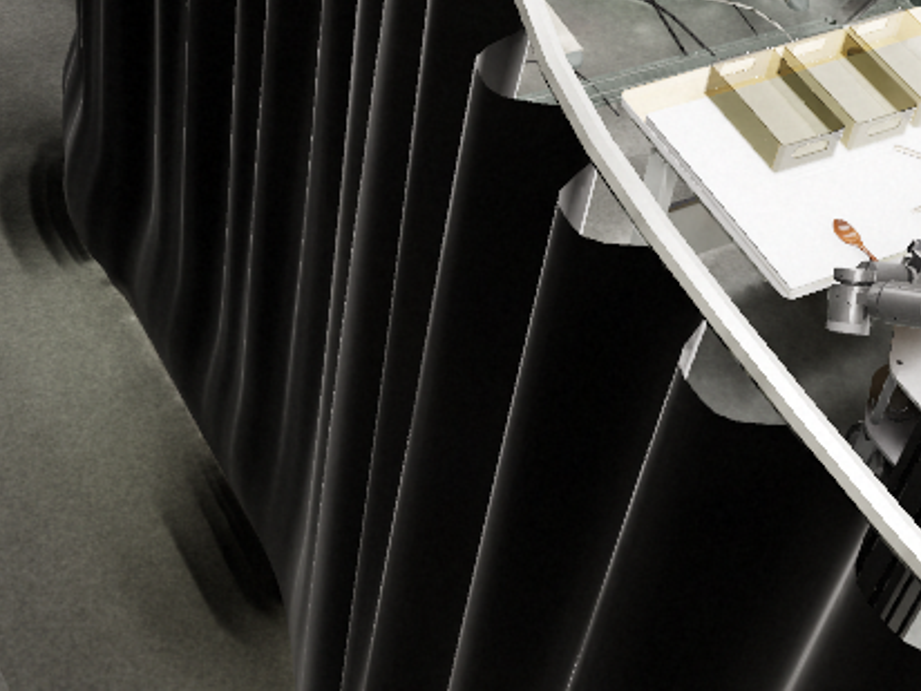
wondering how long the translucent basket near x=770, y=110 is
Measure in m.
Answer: 0.28 m
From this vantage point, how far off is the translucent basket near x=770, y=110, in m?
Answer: 3.77 m
